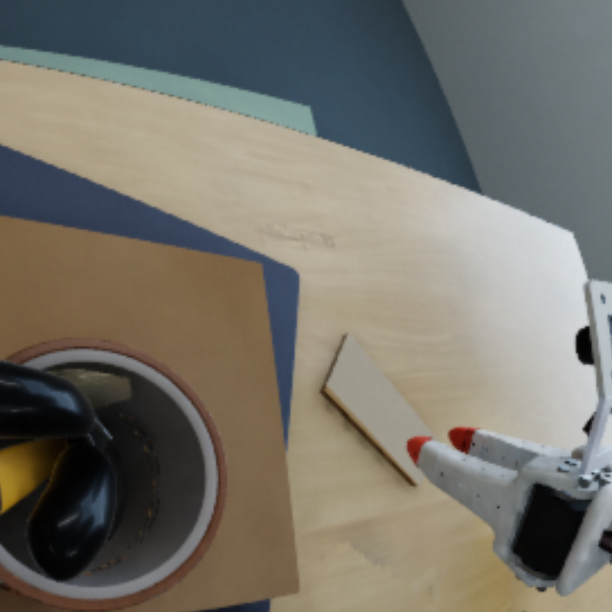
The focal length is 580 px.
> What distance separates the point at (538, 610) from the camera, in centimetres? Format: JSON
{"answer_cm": 53.2}
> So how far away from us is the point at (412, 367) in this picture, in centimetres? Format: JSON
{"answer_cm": 51.4}
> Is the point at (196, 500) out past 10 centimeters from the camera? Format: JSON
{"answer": true}
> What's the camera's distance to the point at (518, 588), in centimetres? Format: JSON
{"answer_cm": 51.9}
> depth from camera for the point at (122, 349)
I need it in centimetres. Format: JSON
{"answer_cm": 19.8}
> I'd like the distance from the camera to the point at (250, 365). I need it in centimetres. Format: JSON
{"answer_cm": 33.4}
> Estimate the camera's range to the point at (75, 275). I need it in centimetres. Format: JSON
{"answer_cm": 28.1}
